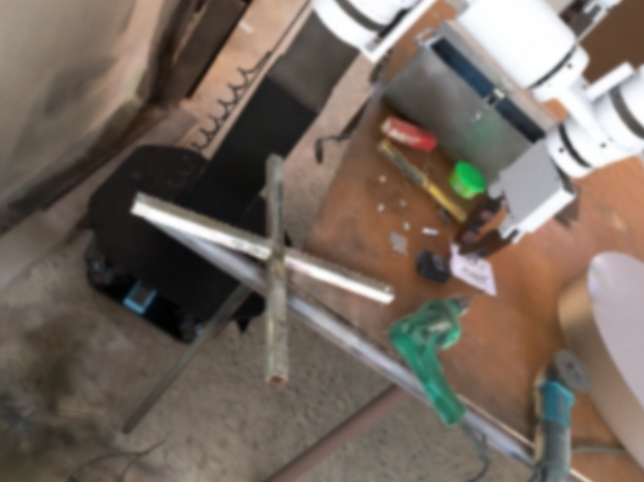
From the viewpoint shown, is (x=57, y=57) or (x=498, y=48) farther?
(x=57, y=57)

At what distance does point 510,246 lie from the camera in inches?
64.43

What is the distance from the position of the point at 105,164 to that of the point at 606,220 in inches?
62.85

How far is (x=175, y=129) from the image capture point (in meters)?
2.200

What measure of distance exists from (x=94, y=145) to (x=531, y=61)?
158.4 centimetres

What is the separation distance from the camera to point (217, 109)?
252.7 cm

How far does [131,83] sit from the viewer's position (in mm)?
2150

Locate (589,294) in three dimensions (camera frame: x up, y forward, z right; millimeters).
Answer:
(-125, 1510, 633)

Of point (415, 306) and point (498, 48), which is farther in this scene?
point (415, 306)

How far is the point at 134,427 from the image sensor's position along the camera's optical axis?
1579mm

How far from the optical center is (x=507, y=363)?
132.0 centimetres

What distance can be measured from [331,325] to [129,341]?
2.650 feet

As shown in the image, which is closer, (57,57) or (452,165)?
(57,57)

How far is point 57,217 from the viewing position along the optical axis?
172.9cm

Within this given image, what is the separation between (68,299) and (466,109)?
1143 mm

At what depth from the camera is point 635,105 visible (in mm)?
799

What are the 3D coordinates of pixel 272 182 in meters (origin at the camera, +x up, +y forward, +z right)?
(0.110, 1.216, -0.091)
